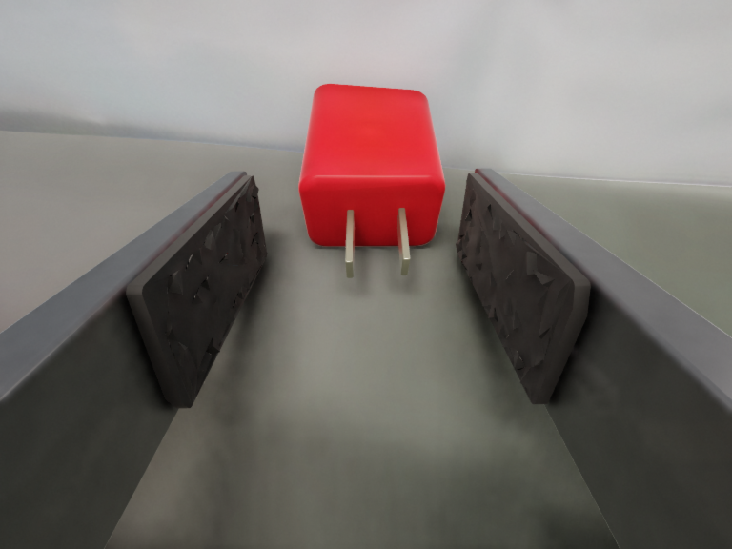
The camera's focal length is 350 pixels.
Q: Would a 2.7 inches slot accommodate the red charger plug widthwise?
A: Yes.
